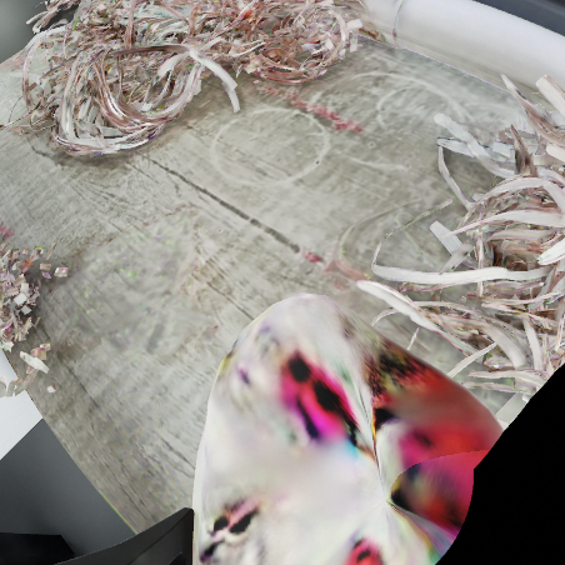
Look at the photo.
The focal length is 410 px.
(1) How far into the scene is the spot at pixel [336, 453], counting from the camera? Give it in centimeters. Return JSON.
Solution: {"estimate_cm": 10.0}
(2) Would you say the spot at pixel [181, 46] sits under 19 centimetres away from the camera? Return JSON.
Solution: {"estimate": false}
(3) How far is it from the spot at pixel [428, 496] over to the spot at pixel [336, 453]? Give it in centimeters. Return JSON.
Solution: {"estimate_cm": 2.7}
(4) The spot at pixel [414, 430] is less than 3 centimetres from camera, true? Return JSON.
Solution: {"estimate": false}
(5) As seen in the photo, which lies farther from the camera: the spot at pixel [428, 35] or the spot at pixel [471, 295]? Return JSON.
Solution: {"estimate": "spot at pixel [428, 35]"}
